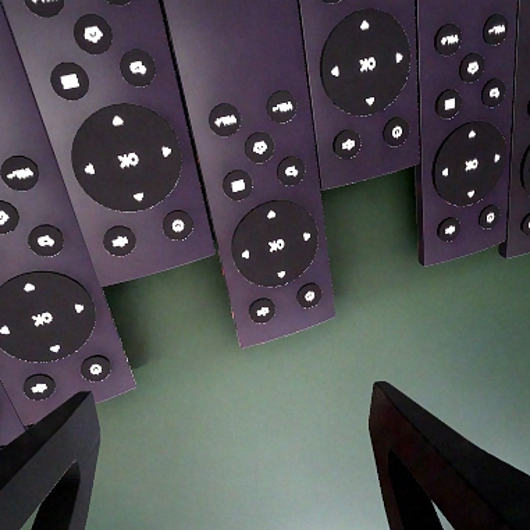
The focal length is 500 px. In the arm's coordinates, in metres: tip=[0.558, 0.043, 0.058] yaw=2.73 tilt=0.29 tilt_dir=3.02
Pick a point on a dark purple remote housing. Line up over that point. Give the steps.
Dark purple remote housing: pixel (451, 88)
Going straight down, the gripper lands at: (171, 263)
Error right in the picture ≈ 0.108 m
Error up in the picture ≈ 0.062 m
Picture right, in the arm's axes = (cos(yaw), sin(yaw)) = (cos(2.73), sin(2.73)) = (-0.916, 0.400)
Picture up, in the arm's axes = (-sin(yaw), cos(yaw)) = (-0.400, -0.916)
Move = error right × picture right + error up × picture up = 0.108 × (-0.916, 0.400) + 0.062 × (-0.400, -0.916) = (-0.124, -0.014) m
New position = tip + move = (0.558, 0.043) + (-0.124, -0.014) = (0.434, 0.029) m
Distance to move = √((-0.124)² + (-0.014)²) = 0.125 m
Lined up before moving (within 0.02 m)? 0.125 ≥ 0.02, so no
